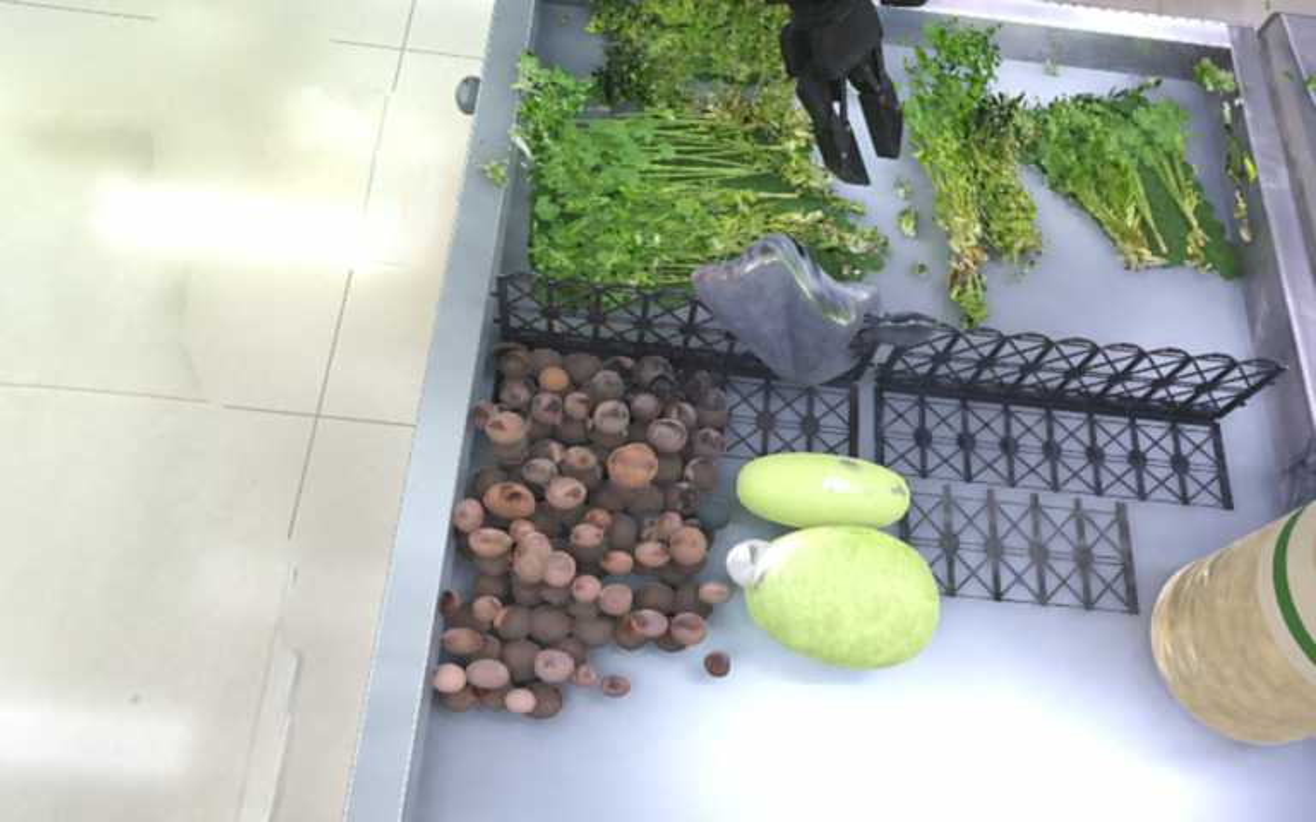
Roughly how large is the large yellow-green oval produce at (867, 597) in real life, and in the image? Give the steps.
Physical span ~ 15.7 cm
Edge pixels: (745, 597), (938, 597)
Span in the image = 938 - 745 = 193 px
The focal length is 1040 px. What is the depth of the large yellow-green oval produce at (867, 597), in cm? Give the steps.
Depth = focal length * physical span / span in the image = 1040 * 15.7 / 193 = 84.6 cm
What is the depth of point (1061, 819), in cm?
88.0
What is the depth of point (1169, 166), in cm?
118.6
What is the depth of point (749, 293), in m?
0.889
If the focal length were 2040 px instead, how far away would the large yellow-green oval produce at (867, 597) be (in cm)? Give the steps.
Depth = focal length * physical span / span in the image = 2040 * 15.7 / 193 = 165.9 cm
